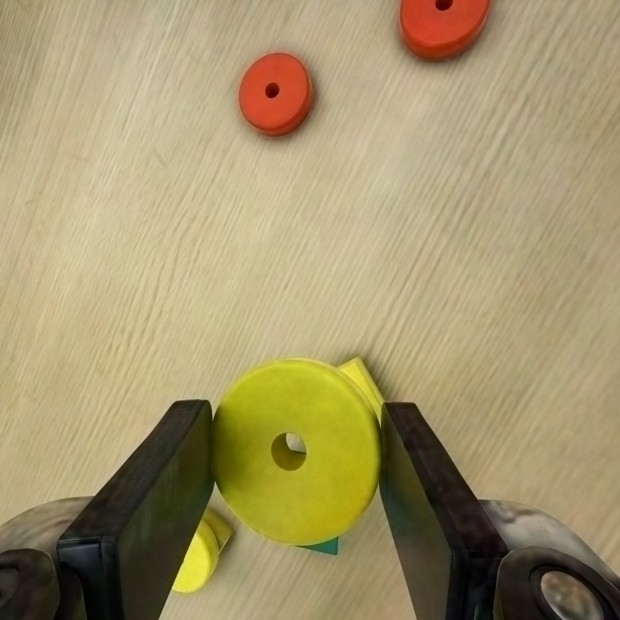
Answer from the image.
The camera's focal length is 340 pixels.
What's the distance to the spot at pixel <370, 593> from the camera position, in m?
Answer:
about 0.171 m
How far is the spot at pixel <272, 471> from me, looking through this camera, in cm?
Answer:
about 6.9 cm
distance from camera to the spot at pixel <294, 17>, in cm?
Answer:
about 17.3 cm
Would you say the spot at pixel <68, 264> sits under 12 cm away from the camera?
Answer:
no
